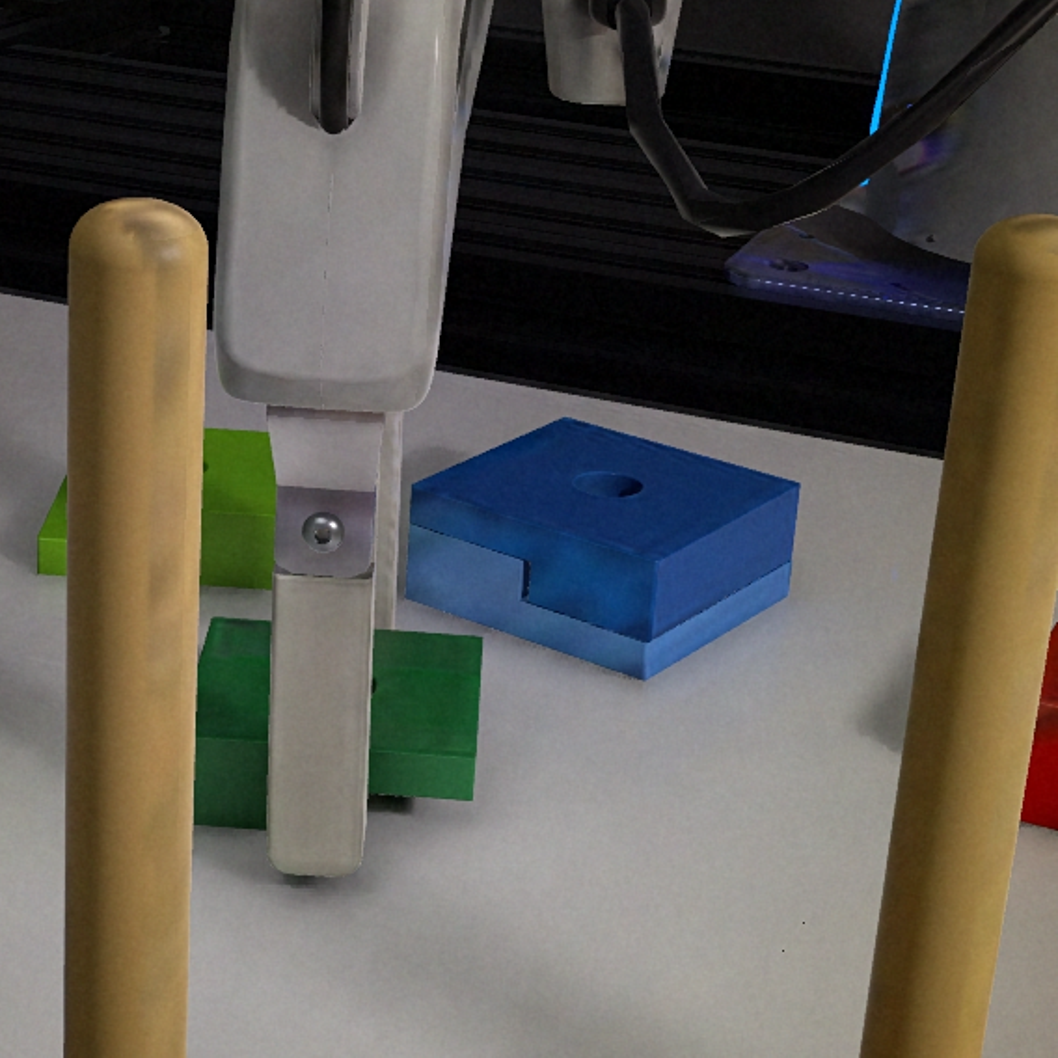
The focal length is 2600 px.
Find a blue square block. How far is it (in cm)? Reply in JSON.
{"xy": [643, 539], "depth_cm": 59.9}
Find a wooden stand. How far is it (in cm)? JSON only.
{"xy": [127, 455], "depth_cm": 25.4}
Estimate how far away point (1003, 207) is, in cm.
88.6
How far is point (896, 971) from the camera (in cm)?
29.2
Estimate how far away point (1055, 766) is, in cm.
53.5
